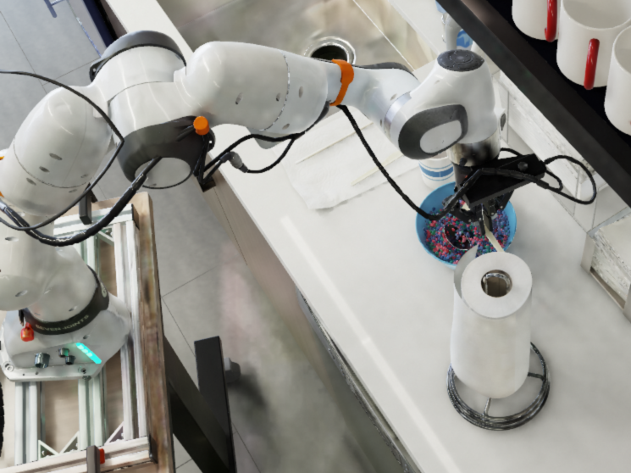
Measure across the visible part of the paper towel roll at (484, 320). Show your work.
True size ≈ 11.3 cm
Endpoints: (453, 319), (530, 323)
Size in pixels = √((530 − 453)² + (323 − 319)²) = 77 px
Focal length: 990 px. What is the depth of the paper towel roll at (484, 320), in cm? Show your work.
Distance = focal length × true size / size in pixels = 990 × 11.3 / 77 = 145.3 cm
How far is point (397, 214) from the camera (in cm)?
180.0
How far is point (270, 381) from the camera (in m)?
2.573
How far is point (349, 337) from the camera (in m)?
1.673
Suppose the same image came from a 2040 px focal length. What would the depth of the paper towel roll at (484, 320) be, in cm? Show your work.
Distance = focal length × true size / size in pixels = 2040 × 11.3 / 77 = 299.4 cm
